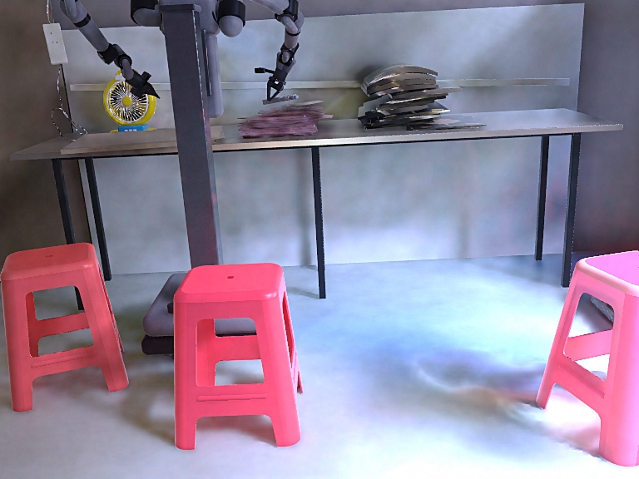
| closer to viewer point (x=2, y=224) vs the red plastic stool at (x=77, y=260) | the red plastic stool at (x=77, y=260) |
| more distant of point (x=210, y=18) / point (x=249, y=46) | point (x=249, y=46) |
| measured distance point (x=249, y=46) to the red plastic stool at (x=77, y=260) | 1.38 m |
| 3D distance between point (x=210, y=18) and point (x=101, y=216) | 1.36 m |
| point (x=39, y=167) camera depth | 3.07 m |
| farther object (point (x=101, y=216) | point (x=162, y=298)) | point (x=101, y=216) |
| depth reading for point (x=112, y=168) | 3.08 m |
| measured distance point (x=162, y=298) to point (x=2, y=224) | 1.30 m |
